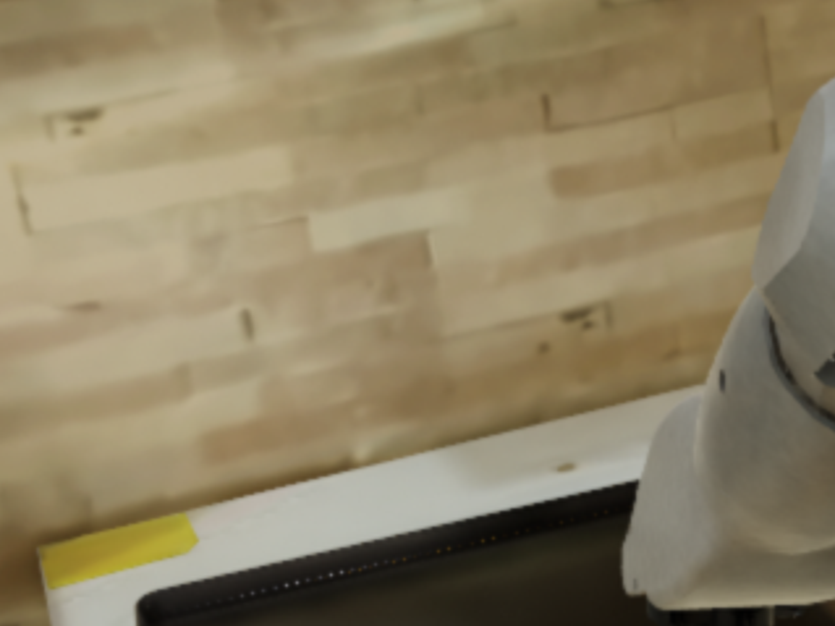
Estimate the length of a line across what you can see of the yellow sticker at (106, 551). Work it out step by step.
Real size ~ 10.9 cm
Edge pixels: (43, 568), (193, 530)
Size in pixels = sqrt((193 - 43)**2 + (568 - 530)**2) = 155 px
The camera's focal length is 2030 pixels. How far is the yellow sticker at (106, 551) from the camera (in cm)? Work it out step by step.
Distance from the camera = focal length * real size / size in pixels = 2030 * 10.9 / 155 = 142.8 cm
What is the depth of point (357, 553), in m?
1.373
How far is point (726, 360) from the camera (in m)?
0.833
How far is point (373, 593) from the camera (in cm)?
133.3
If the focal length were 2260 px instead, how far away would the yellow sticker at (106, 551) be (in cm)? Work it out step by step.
Distance from the camera = focal length * real size / size in pixels = 2260 * 10.9 / 155 = 158.9 cm
